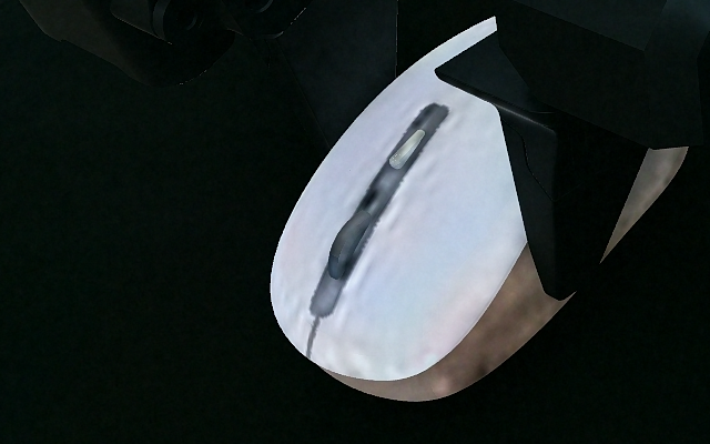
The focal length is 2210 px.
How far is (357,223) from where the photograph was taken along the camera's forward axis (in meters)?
0.441

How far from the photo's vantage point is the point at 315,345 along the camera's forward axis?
447 millimetres

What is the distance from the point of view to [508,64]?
0.383 m

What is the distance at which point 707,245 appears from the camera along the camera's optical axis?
1.534 feet

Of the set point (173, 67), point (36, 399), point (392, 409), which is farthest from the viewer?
point (36, 399)

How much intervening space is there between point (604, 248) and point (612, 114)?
9.1 cm

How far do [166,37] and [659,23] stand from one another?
76 millimetres

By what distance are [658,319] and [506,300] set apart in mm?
40

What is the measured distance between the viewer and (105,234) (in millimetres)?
543

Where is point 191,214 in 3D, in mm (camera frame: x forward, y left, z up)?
(535, 40, 2)

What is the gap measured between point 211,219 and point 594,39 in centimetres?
20.2

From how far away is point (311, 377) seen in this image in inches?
19.17

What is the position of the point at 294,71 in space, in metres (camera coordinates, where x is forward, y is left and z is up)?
(0.460, 0.013, 0.031)

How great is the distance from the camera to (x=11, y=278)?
0.546 meters

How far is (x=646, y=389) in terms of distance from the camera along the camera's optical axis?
45.0cm

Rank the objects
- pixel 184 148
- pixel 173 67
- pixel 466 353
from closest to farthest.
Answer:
pixel 173 67 < pixel 466 353 < pixel 184 148

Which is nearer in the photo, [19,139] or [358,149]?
[358,149]

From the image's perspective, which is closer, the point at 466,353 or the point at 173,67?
the point at 173,67

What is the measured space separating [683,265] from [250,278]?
0.105 meters

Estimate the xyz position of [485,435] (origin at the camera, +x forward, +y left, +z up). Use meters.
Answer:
(0.458, -0.027, -0.044)

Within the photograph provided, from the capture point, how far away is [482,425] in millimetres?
460

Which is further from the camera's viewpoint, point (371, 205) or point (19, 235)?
point (19, 235)

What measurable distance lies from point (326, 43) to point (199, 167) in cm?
9.1
